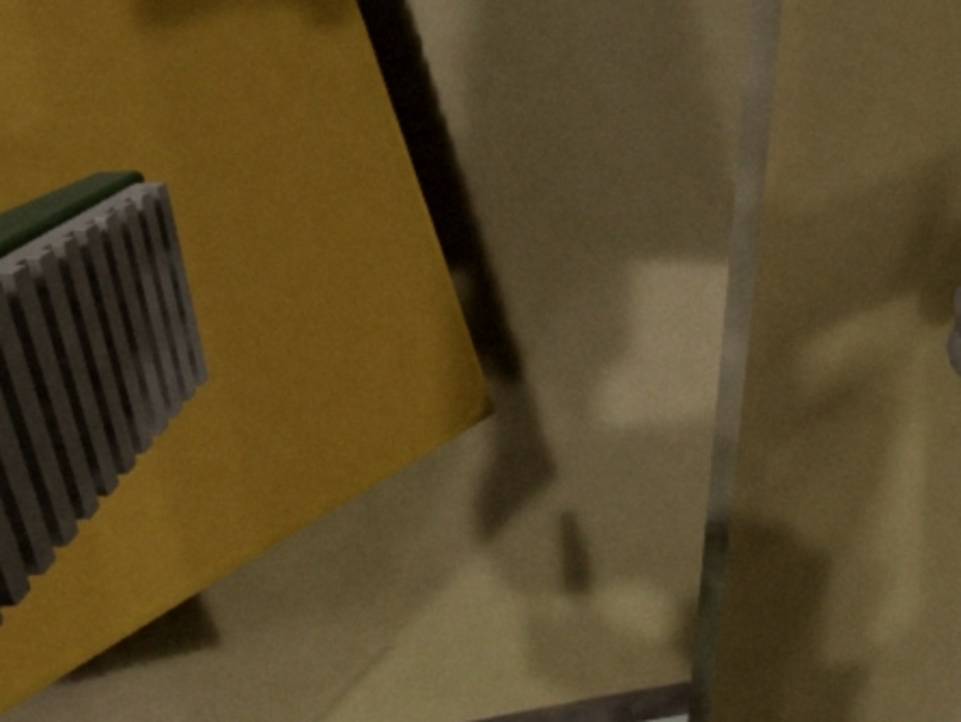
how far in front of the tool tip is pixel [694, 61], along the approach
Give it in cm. Roughly 26.1 cm.
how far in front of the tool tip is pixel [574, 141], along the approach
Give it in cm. Roughly 25.9 cm.
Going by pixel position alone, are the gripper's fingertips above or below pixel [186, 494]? Above.
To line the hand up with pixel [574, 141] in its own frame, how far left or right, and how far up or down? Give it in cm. Left: 0.2 cm, then down: 3.3 cm.
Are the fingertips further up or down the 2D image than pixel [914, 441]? Up.
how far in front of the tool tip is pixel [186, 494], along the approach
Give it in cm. Roughly 9.2 cm.
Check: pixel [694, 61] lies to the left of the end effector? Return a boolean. False
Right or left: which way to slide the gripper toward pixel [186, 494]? Left.
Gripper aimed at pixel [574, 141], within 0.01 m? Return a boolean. False
